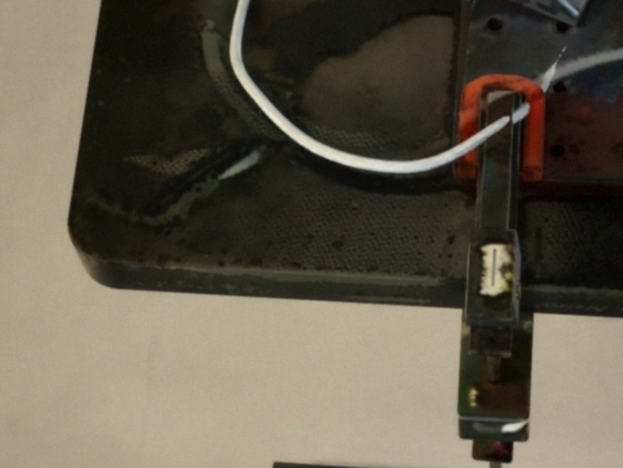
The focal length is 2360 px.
[INFO] front-most of the spot at pixel 119,448, the spot at pixel 229,77: The spot at pixel 229,77.
[INFO] front-most of the spot at pixel 527,188, the spot at pixel 352,351: The spot at pixel 527,188.
[INFO] front-most of the spot at pixel 345,137, the spot at pixel 397,356: The spot at pixel 345,137.
[INFO] camera range to the spot at pixel 196,6: 903 mm.
